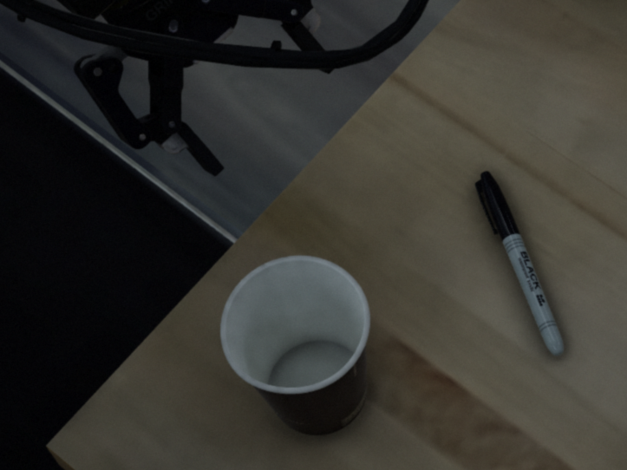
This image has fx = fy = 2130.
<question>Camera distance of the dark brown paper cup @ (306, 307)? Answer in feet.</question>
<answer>4.3</answer>
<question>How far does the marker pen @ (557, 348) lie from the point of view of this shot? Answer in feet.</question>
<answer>4.4</answer>
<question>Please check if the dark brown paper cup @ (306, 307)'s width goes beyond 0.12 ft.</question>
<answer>Yes.</answer>
